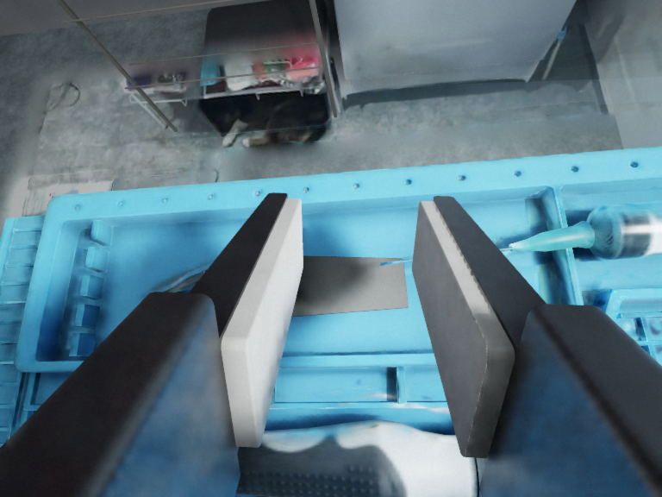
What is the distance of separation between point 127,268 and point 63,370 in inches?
1.32

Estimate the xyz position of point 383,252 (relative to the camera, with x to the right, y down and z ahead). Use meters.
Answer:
(0.016, 0.001, 0.116)

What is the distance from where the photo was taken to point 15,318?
0.126 metres

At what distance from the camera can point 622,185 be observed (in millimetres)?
107

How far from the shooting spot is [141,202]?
124mm

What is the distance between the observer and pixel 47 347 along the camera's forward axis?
118 millimetres

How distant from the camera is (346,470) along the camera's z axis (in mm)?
84

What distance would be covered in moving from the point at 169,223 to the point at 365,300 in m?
0.069

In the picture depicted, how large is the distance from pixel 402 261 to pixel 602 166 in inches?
2.40

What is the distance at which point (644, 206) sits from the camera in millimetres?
97

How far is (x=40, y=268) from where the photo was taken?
0.399ft

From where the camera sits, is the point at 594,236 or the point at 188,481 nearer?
the point at 188,481

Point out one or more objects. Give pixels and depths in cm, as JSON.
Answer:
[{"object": "syringe", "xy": [618, 240], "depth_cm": 9.5}]

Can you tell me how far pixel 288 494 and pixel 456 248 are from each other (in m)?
0.068

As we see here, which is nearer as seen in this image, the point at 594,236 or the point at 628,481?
the point at 628,481

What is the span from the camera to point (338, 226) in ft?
0.395

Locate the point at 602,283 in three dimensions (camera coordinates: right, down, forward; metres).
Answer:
(0.073, 0.009, 0.105)

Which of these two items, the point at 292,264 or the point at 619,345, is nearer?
the point at 619,345
